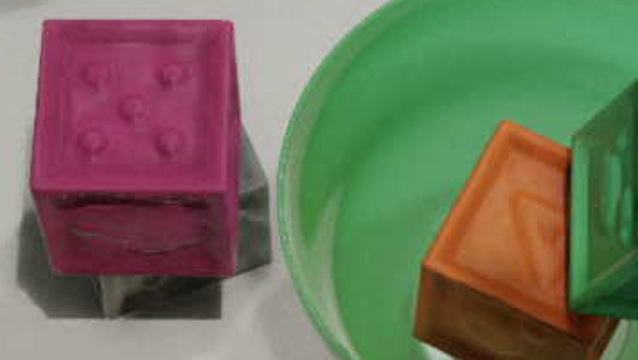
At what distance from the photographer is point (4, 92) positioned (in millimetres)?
855

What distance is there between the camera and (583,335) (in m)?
0.752

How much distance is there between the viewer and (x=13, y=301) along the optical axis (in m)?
0.821

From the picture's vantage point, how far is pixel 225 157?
0.722 m

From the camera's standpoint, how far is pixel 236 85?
768 mm

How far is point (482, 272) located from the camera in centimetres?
76.3

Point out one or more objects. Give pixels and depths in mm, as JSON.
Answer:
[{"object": "pink block", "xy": [128, 180], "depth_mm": 720}, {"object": "orange block", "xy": [473, 310], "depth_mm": 775}]

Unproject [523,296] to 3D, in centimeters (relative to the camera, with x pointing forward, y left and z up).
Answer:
(75.9, -5.8, -3.3)

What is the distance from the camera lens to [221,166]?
0.721 metres

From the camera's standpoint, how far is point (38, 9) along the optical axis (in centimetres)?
86.9
